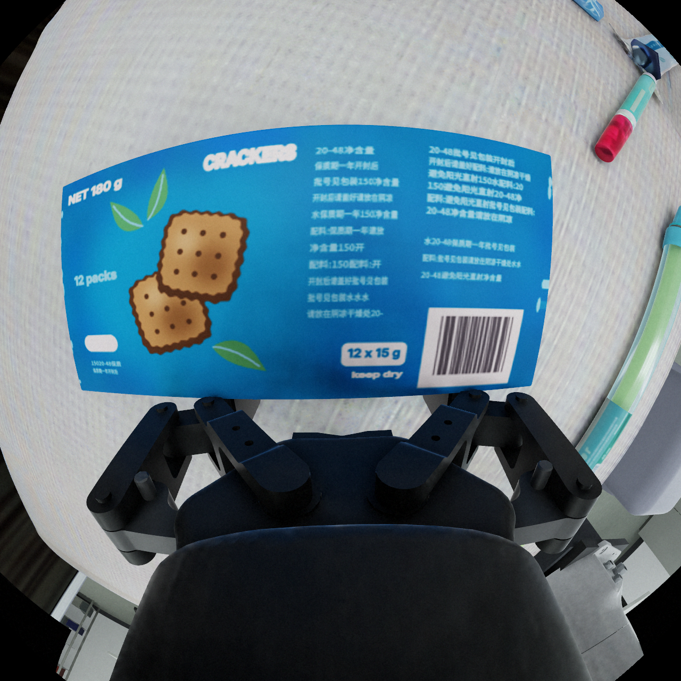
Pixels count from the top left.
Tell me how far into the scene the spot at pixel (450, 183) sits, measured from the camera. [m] about 0.086 m
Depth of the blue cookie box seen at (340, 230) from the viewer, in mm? about 91 mm
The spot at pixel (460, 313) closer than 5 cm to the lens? no
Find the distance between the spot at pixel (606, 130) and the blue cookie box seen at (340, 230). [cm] about 20.7 cm
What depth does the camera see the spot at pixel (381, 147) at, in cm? about 8.3 cm
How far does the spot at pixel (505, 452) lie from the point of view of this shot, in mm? about 98 mm
